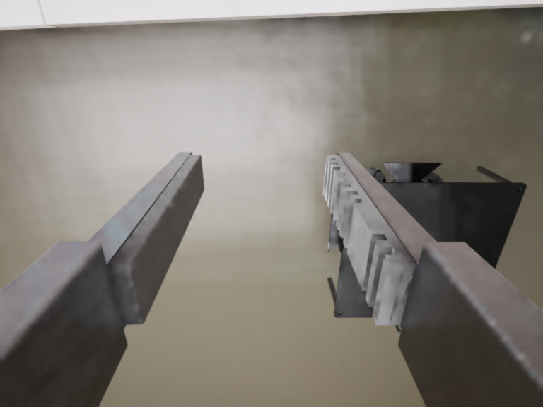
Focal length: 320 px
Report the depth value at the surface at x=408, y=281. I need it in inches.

I'd estimate 1.8 in.

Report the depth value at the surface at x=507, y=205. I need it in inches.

I'd estimate 36.0 in.

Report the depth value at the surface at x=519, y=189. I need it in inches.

I'd estimate 35.4 in.

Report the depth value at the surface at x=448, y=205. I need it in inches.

I'd estimate 35.9 in.

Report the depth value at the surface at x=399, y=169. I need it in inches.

I'd estimate 41.5 in.

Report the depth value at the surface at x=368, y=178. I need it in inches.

I'd estimate 2.9 in.

